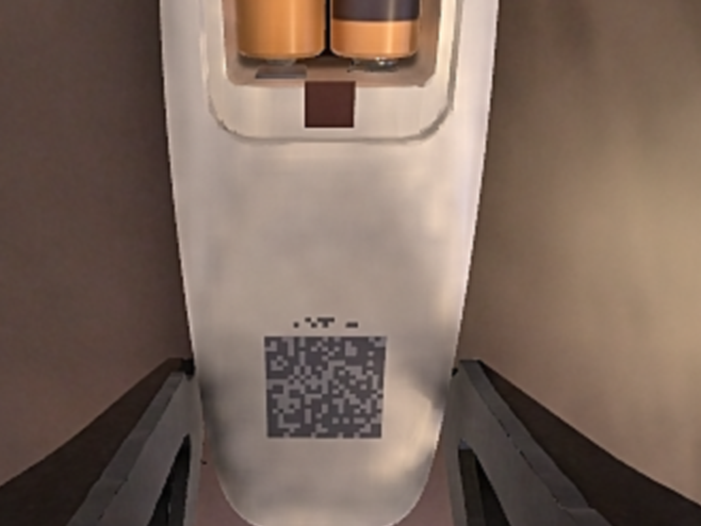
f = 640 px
The camera sees the surface at x=290, y=518 at a depth of 0.097 m.
The surface at x=13, y=354 lies at roughly 0.123 m from the camera.
The distance of the surface at x=661, y=444 from the surface at x=290, y=518 is about 0.085 m.
